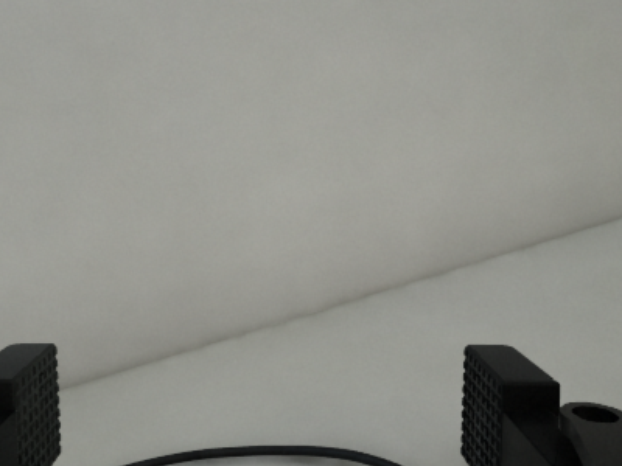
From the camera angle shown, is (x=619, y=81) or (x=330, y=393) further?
(x=619, y=81)

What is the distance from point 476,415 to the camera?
98 mm

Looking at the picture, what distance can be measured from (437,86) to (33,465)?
1.426 feet

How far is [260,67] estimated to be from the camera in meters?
0.42

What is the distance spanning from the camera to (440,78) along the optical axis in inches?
18.94

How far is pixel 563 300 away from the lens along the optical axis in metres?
0.44

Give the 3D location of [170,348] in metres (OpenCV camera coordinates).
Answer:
(-0.093, 0.077, 0.429)

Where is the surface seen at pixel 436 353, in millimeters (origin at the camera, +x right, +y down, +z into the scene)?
(73, 71, 388)

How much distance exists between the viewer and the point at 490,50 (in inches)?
19.51

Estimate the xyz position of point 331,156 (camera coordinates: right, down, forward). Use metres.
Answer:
(0.014, -0.054, 0.454)

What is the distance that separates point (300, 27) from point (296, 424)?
251 millimetres

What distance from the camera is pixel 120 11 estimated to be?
14.80 inches

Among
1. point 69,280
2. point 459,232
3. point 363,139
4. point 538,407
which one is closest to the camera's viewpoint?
point 538,407

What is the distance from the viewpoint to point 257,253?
0.44m

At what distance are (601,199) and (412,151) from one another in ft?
0.65

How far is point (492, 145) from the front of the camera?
513 mm

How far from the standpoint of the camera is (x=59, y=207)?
1.251 feet

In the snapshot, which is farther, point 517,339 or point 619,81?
point 619,81

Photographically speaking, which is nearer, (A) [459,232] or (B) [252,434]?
(B) [252,434]

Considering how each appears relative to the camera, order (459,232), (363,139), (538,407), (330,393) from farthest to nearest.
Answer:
(459,232) > (363,139) > (330,393) > (538,407)

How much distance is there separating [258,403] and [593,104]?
1.247ft

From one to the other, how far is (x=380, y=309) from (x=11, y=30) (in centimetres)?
29.3

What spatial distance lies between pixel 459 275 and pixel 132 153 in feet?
0.86
